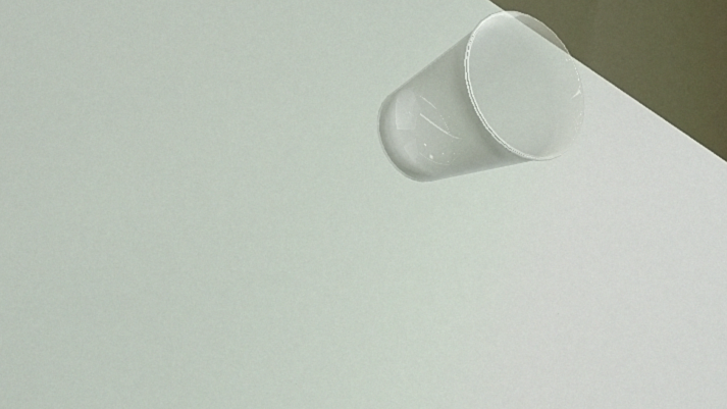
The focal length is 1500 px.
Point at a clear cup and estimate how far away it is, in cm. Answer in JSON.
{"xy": [502, 122], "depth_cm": 97.2}
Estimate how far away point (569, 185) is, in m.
1.05
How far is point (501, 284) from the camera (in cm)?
99.7
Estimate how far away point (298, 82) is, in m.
0.95
